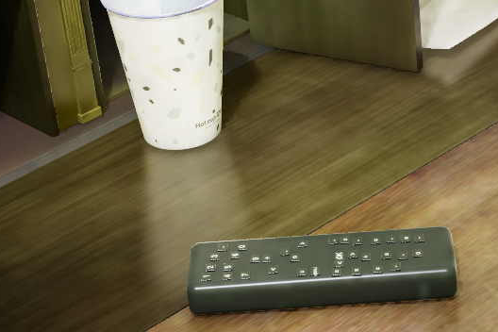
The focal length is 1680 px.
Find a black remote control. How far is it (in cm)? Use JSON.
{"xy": [268, 267], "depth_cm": 103.3}
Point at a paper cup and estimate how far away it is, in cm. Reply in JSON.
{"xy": [166, 98], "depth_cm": 119.4}
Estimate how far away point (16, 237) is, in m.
1.14
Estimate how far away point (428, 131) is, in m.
1.21
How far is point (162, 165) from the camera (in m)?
1.21
